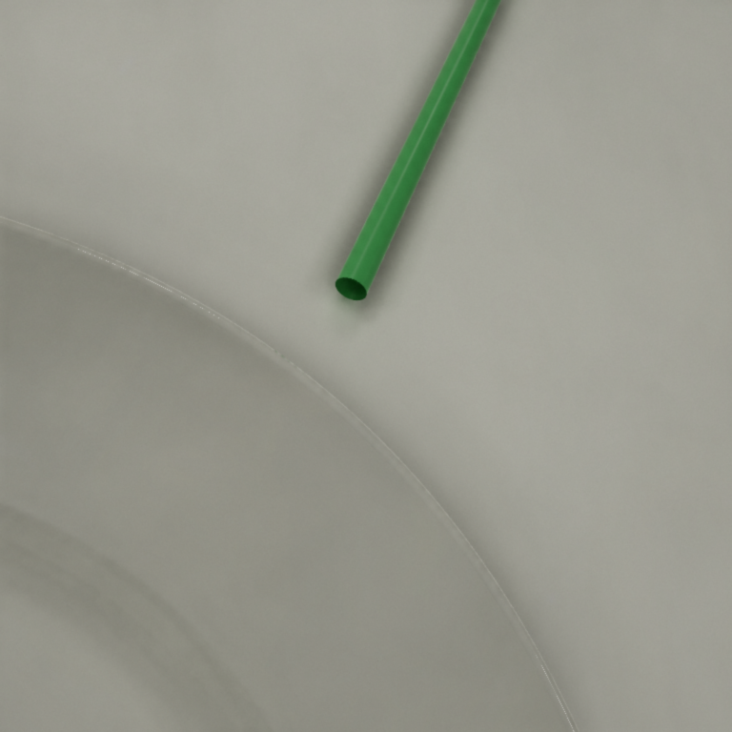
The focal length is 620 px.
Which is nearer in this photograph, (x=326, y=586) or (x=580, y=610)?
(x=326, y=586)

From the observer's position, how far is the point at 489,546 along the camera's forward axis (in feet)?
0.445

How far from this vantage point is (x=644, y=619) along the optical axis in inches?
5.55

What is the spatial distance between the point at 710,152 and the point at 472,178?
10.6 centimetres

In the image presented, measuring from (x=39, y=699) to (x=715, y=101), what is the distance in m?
0.279

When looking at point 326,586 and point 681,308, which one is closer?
point 326,586

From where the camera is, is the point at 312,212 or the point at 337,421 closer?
the point at 337,421

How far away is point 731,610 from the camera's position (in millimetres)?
150

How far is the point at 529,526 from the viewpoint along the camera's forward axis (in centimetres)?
14.1

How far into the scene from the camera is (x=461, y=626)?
0.097 metres

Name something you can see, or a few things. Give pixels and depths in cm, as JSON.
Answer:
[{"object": "green straw", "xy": [439, 96], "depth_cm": 17.6}]

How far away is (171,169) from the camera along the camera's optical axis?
148 millimetres

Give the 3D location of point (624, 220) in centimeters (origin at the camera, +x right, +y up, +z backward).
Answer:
(8.1, 4.5, -19.4)

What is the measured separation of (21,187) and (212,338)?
0.068 meters

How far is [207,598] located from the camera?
0.096m

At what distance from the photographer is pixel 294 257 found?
14.9 cm

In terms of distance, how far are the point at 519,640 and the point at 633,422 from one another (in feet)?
0.279

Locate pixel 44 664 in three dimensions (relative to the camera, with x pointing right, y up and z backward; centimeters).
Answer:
(-4.8, -4.5, -9.3)
